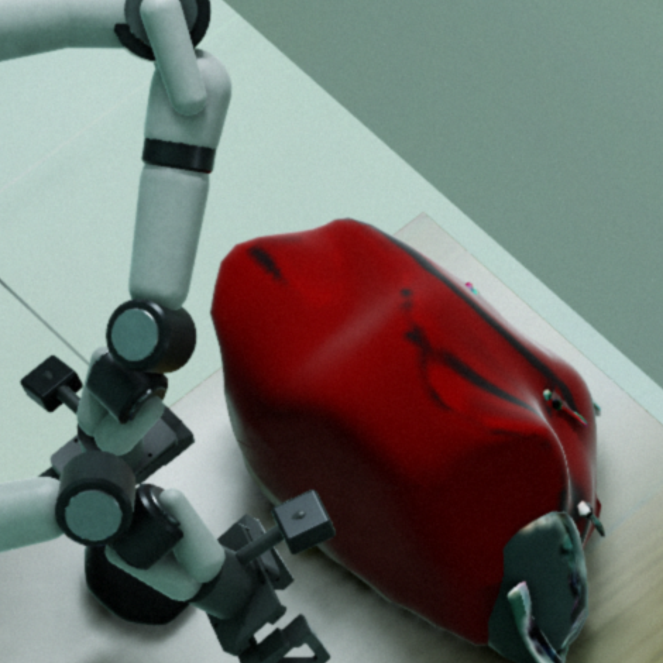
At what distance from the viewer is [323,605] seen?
413.0 centimetres

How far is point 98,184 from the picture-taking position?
5276 millimetres

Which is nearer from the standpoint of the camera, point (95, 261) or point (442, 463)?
point (442, 463)

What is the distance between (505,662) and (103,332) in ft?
3.901

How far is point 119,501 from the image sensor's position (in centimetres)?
354.8

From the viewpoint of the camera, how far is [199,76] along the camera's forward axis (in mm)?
3772

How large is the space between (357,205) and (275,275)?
1201 mm

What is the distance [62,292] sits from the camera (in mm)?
5191

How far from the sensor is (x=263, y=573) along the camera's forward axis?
143.65 inches

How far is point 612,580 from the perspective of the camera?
4.151 meters

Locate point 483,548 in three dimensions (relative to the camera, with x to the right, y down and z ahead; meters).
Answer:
(0.140, 0.199, 3.992)

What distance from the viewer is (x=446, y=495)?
12.976 feet

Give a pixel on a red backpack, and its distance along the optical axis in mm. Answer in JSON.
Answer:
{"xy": [385, 428], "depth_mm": 3940}

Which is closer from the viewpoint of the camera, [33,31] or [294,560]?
[33,31]

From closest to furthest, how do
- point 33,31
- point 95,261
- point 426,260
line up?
point 33,31 → point 426,260 → point 95,261

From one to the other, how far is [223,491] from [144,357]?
0.433m

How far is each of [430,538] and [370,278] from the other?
0.255 metres

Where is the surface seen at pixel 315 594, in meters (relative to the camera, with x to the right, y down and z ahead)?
(-0.016, 0.251, 4.136)
